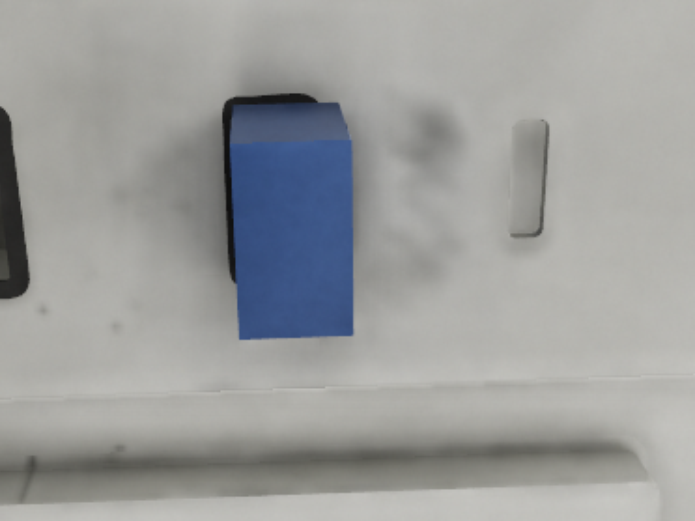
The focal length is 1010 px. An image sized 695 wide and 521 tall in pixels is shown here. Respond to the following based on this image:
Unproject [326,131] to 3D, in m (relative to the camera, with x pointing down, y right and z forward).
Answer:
(-0.013, -0.002, 0.101)

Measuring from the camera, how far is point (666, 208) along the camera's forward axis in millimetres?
121

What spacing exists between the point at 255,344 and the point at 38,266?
1.08 inches

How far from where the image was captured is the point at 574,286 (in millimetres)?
124

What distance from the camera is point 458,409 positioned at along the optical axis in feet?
0.456

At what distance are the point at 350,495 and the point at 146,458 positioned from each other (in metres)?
0.028

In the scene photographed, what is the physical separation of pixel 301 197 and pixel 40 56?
0.112 feet

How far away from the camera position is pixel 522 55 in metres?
0.113

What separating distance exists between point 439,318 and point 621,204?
0.082 feet

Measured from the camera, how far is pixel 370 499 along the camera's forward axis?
0.132 m

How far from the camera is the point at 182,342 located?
0.400 ft

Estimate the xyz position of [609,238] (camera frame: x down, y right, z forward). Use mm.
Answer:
(-3, 31, 122)

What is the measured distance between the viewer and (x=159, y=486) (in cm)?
13.2

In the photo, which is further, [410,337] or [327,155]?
[410,337]

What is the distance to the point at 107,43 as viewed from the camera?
0.108m

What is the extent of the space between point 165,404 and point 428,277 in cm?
4.0

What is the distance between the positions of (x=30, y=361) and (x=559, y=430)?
0.071m

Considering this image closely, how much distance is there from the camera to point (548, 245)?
0.400 feet

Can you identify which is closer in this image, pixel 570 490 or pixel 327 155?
pixel 327 155

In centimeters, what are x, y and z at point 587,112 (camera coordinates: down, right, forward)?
(-1.7, 2.7, 11.6)
